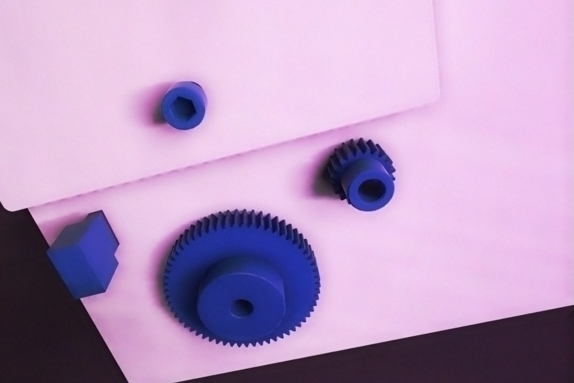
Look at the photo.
Query: How wide is the small blue toothed cylinder at <351, 167> where the fingers would close on it (centimetres)? Just the number.
Result: 2.2
